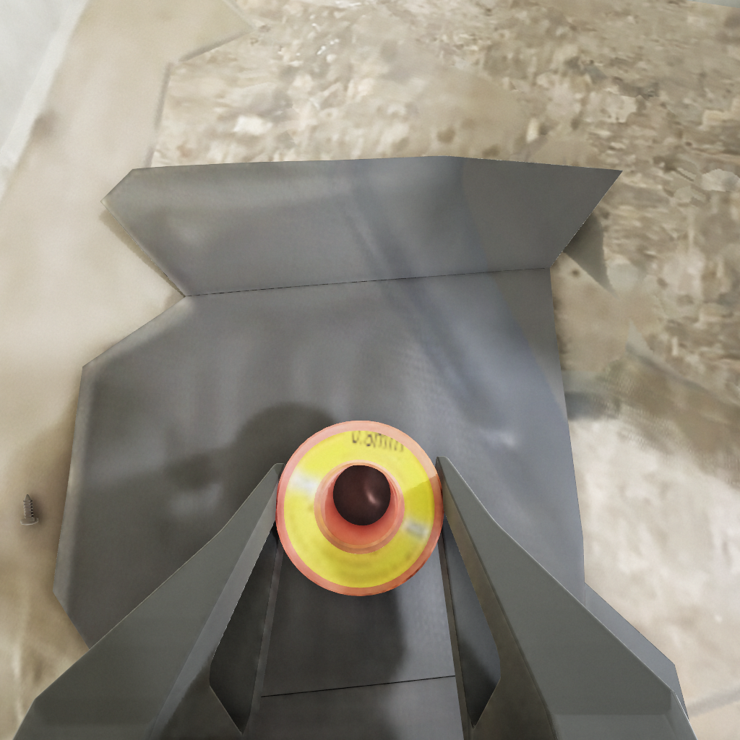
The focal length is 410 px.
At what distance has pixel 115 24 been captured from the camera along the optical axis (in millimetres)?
219

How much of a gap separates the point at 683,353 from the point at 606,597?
4.18 inches

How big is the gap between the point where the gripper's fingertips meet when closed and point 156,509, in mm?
84

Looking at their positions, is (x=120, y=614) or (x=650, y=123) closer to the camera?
(x=120, y=614)

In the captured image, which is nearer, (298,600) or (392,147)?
(298,600)

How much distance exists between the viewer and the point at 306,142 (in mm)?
201

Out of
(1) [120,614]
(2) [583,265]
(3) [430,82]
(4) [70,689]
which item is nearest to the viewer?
(4) [70,689]

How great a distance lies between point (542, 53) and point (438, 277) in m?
0.143

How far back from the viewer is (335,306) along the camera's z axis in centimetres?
17.6

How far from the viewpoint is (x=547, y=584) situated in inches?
2.98

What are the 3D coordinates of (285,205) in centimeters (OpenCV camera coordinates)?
(-3.5, -6.7, 16.9)

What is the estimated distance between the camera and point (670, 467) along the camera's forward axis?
6.56 inches

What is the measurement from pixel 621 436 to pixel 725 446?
4.3 cm

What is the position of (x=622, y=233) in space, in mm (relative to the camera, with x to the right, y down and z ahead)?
(117, -63, 191)

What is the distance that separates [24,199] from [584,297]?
0.260 metres

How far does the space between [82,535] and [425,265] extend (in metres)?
0.170

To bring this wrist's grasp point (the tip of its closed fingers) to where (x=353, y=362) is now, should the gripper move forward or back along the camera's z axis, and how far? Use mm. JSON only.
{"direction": "forward", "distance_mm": 39}

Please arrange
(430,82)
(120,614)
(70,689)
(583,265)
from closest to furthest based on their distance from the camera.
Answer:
(70,689) < (120,614) < (583,265) < (430,82)

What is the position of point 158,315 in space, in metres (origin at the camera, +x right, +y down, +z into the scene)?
(-0.089, -0.023, 0.174)

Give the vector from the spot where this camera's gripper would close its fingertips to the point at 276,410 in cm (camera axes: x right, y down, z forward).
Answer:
(-3.4, -1.6, 3.4)

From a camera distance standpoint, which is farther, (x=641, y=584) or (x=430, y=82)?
(x=430, y=82)

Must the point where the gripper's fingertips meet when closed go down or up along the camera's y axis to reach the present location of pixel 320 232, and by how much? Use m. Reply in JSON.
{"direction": "up", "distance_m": 0.090}

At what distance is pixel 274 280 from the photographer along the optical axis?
0.177 m

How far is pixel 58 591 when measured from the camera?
14.8cm

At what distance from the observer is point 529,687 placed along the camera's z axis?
6.0cm

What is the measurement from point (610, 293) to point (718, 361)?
5.3cm

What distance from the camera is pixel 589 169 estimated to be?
0.555 ft
